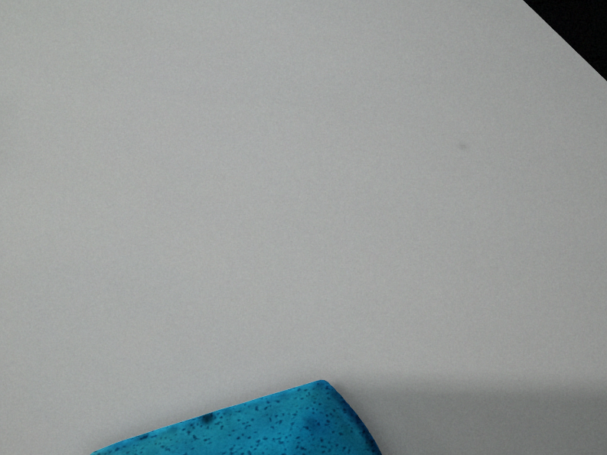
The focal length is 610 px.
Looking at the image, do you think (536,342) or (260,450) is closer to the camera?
(260,450)

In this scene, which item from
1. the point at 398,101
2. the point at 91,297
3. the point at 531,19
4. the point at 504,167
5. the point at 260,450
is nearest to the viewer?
the point at 260,450

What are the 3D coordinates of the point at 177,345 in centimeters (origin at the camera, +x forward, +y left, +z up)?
(19.3, 4.0, -3.7)

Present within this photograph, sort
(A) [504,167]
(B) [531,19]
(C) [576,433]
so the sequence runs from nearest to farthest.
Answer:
(C) [576,433], (A) [504,167], (B) [531,19]

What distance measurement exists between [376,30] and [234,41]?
0.239 ft

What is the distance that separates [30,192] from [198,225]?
0.068m

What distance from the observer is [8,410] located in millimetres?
176

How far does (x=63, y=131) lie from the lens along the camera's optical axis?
0.834 feet

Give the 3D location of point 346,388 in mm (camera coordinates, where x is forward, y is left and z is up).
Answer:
(187, -13, -49)

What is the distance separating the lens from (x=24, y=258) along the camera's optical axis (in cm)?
21.1

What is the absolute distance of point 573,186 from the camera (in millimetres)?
247

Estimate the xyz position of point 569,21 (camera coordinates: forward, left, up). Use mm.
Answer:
(1085, -463, 359)

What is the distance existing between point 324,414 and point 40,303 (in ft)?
0.337

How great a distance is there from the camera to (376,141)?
0.259 metres

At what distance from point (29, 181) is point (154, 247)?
0.062 meters

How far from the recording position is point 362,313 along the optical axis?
0.669ft

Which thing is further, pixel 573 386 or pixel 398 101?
pixel 398 101

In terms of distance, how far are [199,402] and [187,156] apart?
10.6cm

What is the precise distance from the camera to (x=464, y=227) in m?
0.230

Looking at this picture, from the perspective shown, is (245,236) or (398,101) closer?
(245,236)

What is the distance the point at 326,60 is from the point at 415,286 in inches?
5.22

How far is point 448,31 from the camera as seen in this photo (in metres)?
0.315

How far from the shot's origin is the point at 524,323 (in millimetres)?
205
